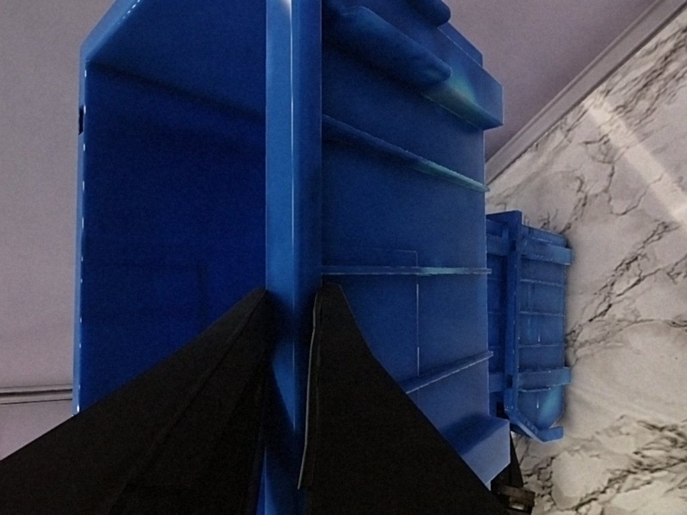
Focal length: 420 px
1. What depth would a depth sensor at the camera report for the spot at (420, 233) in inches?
5.4 inches
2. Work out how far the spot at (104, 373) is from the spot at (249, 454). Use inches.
5.5 inches
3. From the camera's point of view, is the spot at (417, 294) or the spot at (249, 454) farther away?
The spot at (417, 294)
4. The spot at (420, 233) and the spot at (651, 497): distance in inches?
17.6 inches
